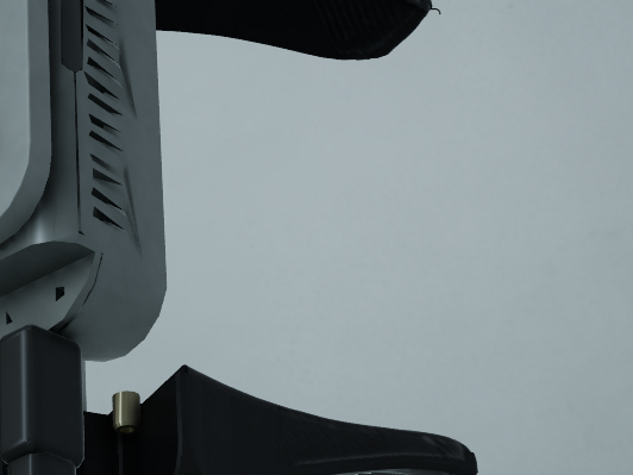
### Identify the one closer to the camera: pixel (x=23, y=193) or pixel (x=311, y=288).
Pixel (x=23, y=193).

### What's the camera's distance to pixel (x=563, y=156)?
28.9 in.

### distance camera pixel (x=223, y=343)
28.1 in.

